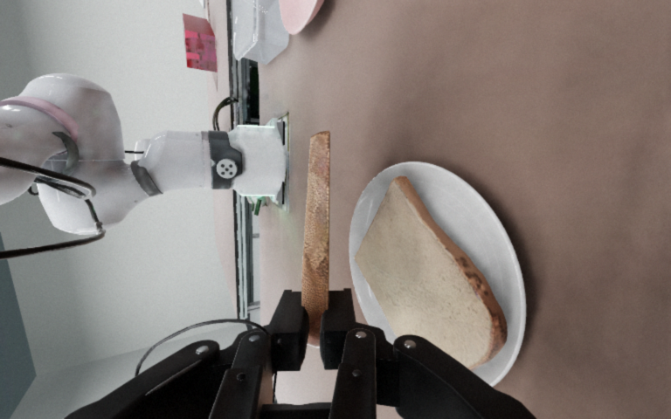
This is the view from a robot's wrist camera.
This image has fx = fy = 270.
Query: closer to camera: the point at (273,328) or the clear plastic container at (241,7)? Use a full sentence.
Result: Checking the point at (273,328) against the clear plastic container at (241,7), the one with less depth is the point at (273,328).
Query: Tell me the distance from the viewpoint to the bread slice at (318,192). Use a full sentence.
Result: The bread slice at (318,192) sits 171 mm from the camera.
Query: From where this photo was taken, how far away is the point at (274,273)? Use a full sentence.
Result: The picture puts the point at (274,273) at a depth of 686 mm.
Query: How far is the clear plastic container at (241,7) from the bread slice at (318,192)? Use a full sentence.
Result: Going straight from the clear plastic container at (241,7) to the bread slice at (318,192) covers 543 mm.
